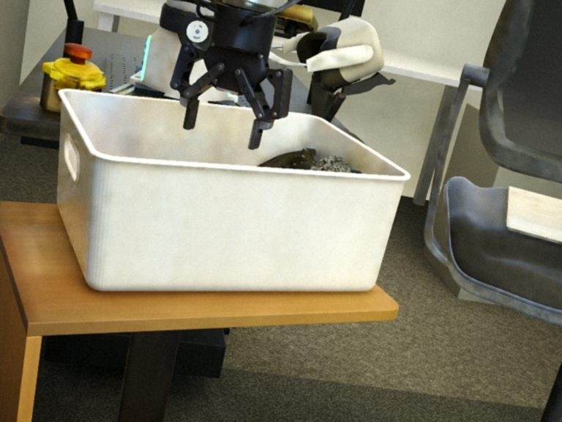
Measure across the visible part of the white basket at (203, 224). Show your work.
Actual size ≈ 41.0 cm
Opposite edges: (57, 186), (392, 221)
Size in the image = √((392 − 57)² + (221 − 186)²) = 337 px
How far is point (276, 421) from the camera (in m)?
1.946
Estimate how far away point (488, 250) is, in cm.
107.5
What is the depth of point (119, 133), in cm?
108.1
